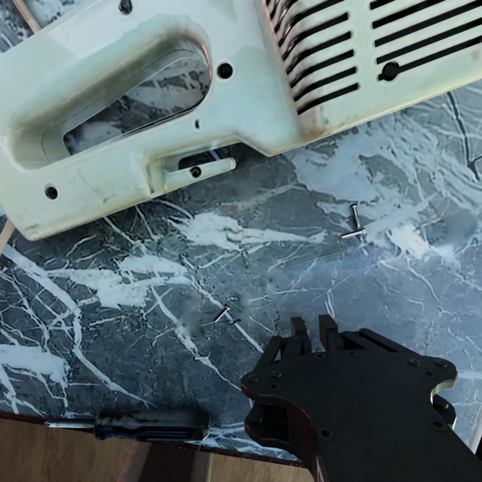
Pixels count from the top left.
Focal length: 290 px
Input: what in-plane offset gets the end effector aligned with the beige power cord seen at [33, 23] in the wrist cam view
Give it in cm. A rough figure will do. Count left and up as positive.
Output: [+17, +19]
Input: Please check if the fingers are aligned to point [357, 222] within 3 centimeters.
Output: No.
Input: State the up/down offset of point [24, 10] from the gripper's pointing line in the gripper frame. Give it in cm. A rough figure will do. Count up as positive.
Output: +20
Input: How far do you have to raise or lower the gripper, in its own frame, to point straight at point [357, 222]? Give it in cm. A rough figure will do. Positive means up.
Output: +7
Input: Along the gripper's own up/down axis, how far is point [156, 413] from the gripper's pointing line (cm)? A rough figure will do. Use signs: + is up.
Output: -7
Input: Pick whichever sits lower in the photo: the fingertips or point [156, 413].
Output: Point [156, 413].
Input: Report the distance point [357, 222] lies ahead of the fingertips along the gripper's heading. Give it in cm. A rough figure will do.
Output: 2
